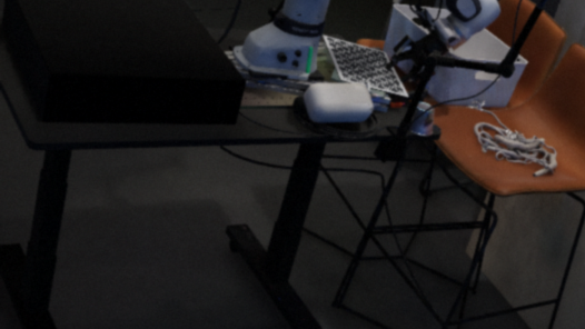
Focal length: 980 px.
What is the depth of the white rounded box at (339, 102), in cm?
242.6
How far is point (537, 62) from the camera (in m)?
3.088
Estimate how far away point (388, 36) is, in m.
3.090
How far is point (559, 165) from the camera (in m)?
2.839
